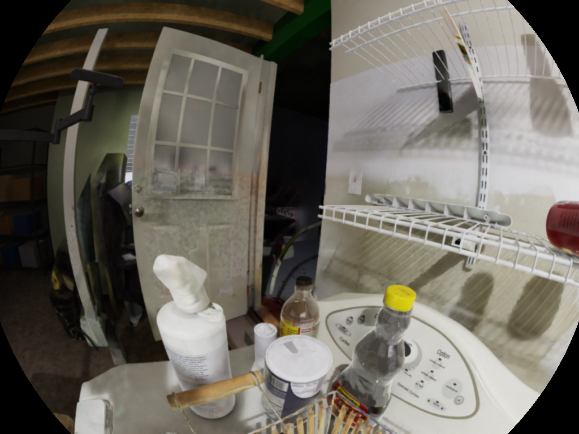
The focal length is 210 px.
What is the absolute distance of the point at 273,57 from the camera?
4.219ft

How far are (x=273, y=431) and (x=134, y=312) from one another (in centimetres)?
185.9

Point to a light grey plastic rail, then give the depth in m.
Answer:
(443,207), 0.416 m

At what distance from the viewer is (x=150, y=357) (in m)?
1.076

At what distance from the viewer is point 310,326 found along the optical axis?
330 millimetres

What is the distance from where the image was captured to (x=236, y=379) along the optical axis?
179mm

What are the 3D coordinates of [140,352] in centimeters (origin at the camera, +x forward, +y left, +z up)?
(108.0, 111.7, -102.0)

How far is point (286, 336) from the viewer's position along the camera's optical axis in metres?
0.262

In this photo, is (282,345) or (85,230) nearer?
(282,345)

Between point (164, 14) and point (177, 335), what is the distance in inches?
70.38

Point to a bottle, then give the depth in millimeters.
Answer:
(299, 310), 331 millimeters

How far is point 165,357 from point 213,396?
1530 mm

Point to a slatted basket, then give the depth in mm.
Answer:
(231, 384), 171 mm

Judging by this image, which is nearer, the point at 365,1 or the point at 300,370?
the point at 300,370

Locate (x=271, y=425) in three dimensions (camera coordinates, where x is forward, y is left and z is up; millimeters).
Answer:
(146, 19, -220)

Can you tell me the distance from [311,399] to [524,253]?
12.21 inches

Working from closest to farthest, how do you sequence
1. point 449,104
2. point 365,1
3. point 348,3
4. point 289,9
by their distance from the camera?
point 449,104 → point 365,1 → point 348,3 → point 289,9

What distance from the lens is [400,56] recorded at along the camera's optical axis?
497 mm

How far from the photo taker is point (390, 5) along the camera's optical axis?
1.498 feet

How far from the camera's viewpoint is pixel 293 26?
0.991 metres
